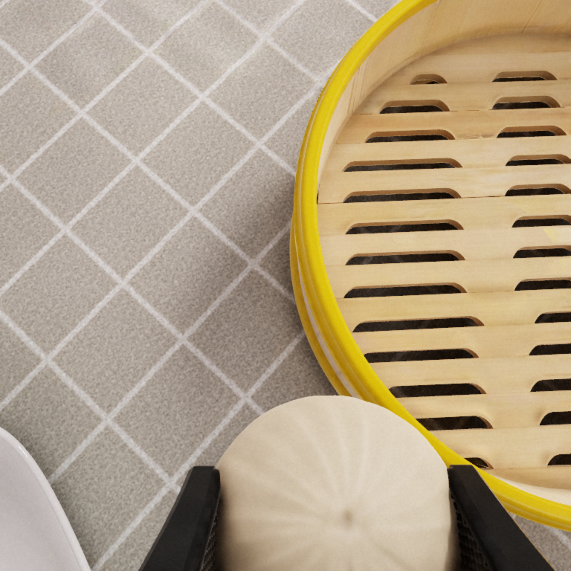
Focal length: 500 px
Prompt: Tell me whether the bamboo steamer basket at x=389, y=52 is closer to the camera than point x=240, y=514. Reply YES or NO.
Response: NO

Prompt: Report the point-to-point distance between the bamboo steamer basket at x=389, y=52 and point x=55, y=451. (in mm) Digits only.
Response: 222

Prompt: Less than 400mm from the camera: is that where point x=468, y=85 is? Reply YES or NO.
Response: YES

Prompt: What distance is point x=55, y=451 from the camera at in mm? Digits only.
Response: 215

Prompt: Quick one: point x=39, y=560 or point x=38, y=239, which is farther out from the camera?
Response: point x=38, y=239

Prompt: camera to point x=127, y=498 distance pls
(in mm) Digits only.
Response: 211

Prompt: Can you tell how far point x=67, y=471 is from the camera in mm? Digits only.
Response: 213

